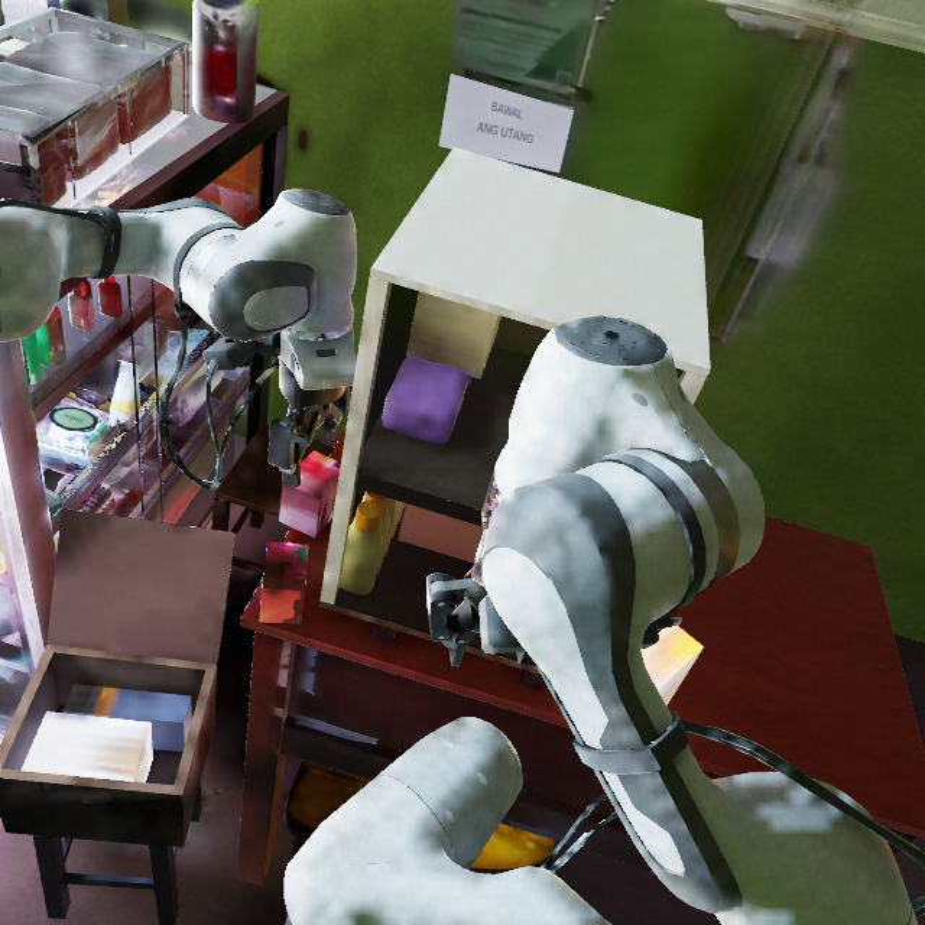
Q: How wide is the red carton located at x=284, y=600 from the gripper's point of view? Tell me briefly.
A: 4.6 cm wide.
Q: What is the longest dimension of the red carton located at x=284, y=600? Answer in a sentence.
A: I'd put the red carton located at x=284, y=600 at 9.0 cm.
Q: which is nearer, the red carton located at x=284, y=600 or the stool located at x=57, y=901
Answer in a sentence.
A: The red carton is in front.
